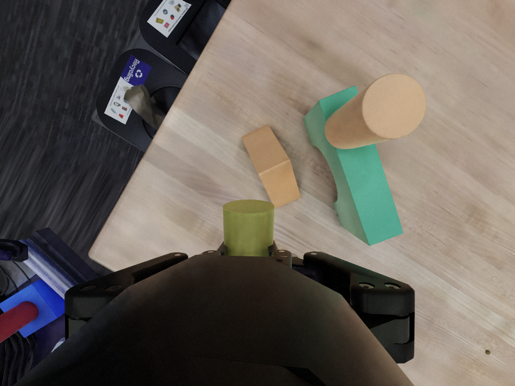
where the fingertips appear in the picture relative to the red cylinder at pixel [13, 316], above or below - Above
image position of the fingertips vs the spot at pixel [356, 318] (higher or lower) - Higher
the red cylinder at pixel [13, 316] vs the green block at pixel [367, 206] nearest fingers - The green block
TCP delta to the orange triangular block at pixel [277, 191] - Right: 3 cm / up: 5 cm / forward: 8 cm
